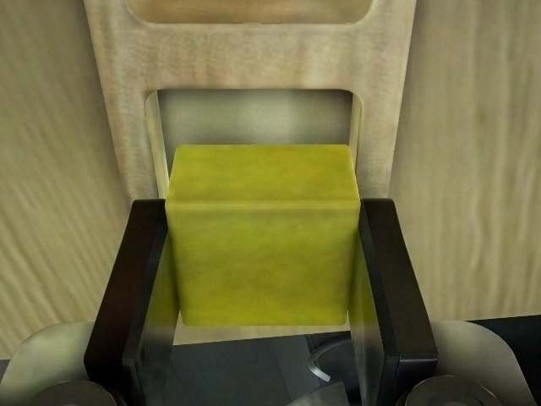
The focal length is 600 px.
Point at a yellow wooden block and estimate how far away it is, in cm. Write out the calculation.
Position in the image: (263, 267)
Endpoints: (169, 235), (356, 235)
Size in pixels = 356 - 169 = 187 px
True size ≈ 3.1 cm
Depth = focal length · true size / size in pixels = 600 · 3.1 / 187 = 9.9 cm
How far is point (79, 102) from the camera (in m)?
0.12
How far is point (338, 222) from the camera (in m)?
0.10
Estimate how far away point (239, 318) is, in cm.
11.2
